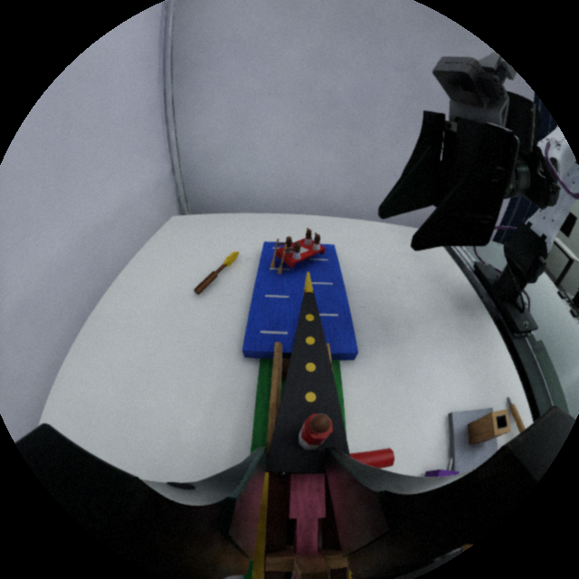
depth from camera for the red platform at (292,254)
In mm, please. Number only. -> 304
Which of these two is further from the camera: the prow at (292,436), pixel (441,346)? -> pixel (441,346)
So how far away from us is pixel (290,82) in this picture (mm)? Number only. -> 323
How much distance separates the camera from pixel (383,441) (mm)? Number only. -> 162
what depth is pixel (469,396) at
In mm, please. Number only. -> 182
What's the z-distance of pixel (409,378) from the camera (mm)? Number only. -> 211
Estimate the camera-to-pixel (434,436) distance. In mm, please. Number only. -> 156
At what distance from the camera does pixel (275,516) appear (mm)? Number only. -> 76
